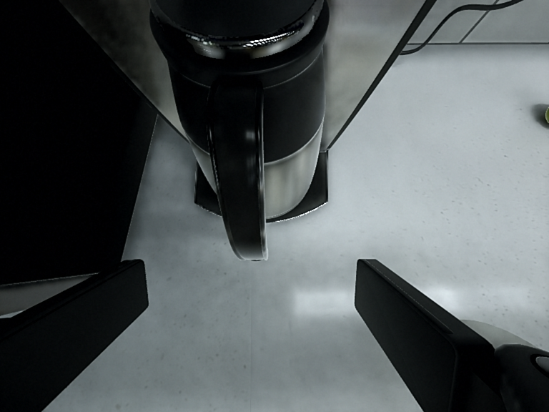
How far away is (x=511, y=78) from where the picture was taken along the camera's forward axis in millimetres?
343

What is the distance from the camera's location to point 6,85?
0.391 feet

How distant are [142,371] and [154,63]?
1.089ft

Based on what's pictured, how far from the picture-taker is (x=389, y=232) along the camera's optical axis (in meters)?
0.256

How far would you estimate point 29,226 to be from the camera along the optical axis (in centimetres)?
13.1

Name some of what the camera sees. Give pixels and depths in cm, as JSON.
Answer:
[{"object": "power cord", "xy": [501, 6], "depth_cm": 25.3}, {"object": "coffee carafe", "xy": [227, 113], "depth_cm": 7.0}]

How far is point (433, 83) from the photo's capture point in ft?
1.107

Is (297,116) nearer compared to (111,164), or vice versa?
(297,116)

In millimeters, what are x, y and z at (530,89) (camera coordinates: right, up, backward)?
(516, 235, -335)

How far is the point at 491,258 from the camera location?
247 mm

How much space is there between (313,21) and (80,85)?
231 mm

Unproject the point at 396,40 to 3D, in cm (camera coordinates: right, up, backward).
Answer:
(8.4, 11.4, -11.4)

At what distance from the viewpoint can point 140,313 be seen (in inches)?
2.53

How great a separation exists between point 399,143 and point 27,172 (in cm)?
46.0

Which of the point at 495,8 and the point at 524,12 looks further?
the point at 524,12

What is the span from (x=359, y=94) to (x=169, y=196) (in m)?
0.288

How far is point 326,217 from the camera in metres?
0.261

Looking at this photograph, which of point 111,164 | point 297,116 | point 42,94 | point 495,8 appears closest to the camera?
point 297,116
